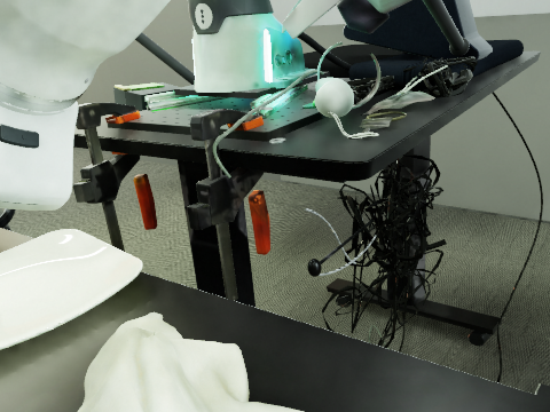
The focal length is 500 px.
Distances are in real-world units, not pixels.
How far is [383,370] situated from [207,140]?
328 mm

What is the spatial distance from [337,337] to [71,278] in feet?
0.991

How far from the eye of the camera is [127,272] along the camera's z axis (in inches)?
20.58

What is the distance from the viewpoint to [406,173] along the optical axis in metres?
1.402

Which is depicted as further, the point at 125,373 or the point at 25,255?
the point at 25,255

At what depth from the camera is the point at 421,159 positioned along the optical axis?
139.1 centimetres

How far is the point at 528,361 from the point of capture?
4.545ft

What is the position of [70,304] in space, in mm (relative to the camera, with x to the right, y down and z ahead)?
(-196, 95, 496)

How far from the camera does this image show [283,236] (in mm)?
2310

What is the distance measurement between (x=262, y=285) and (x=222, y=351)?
1593 millimetres

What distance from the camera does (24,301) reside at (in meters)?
0.518

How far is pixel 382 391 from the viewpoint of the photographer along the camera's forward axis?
0.352m

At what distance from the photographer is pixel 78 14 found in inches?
9.29

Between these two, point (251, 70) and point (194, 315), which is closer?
point (194, 315)

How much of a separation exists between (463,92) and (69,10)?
0.718m

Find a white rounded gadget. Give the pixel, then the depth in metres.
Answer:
[339, 101], 0.606 metres

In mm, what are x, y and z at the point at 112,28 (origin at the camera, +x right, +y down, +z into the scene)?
(-78, -87, 249)
